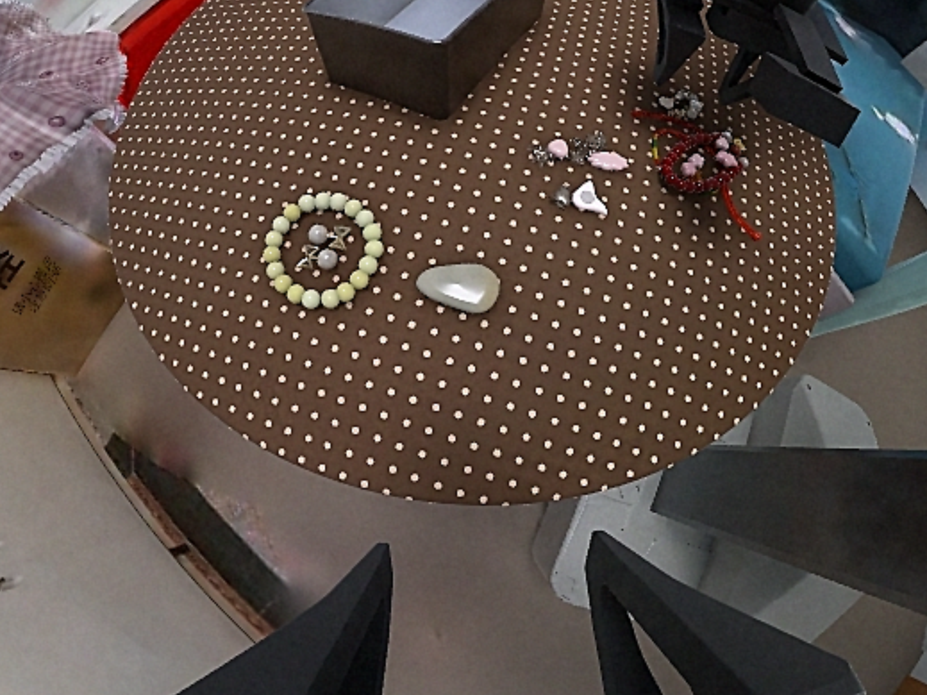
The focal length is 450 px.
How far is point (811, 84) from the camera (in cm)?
10.4
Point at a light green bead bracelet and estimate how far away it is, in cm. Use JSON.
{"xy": [281, 283], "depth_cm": 22.5}
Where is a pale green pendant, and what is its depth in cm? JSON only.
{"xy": [474, 281], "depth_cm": 22.6}
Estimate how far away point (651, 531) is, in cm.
69.2
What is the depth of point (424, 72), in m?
0.198
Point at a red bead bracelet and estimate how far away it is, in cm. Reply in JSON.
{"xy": [679, 183], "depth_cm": 22.7}
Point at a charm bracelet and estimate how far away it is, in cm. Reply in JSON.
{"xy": [608, 161], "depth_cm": 23.4}
